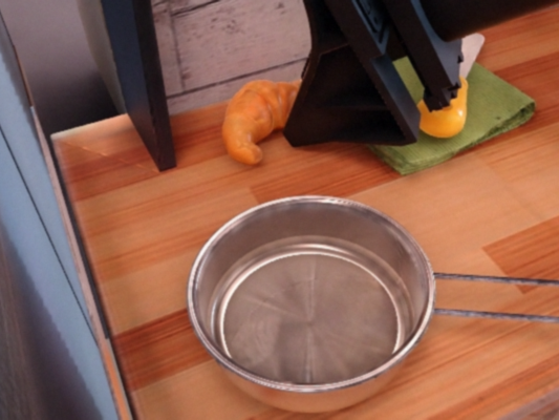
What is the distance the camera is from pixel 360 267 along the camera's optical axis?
286 mm

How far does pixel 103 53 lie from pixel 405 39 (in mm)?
919

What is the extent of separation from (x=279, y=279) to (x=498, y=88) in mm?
190

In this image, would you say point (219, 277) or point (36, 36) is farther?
point (36, 36)

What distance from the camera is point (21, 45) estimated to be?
146.6 cm

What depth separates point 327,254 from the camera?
292 millimetres

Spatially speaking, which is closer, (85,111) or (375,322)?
(375,322)

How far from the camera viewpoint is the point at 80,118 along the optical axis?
4.125 feet

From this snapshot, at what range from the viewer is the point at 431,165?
1.098 feet

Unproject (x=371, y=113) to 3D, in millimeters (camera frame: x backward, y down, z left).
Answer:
(-308, -48, -46)

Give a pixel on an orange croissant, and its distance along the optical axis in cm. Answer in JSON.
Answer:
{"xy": [265, 99], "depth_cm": 34.8}

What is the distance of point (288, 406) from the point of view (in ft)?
0.759

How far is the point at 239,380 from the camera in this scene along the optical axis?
234mm

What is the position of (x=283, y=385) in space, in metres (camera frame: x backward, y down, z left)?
(-0.213, 0.061, -0.001)

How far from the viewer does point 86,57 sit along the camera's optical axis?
142.1 cm

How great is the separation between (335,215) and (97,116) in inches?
42.26

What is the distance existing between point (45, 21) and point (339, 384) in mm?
1553

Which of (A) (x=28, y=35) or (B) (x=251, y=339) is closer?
(B) (x=251, y=339)

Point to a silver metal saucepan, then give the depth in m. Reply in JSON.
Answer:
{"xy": [328, 337], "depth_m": 0.261}
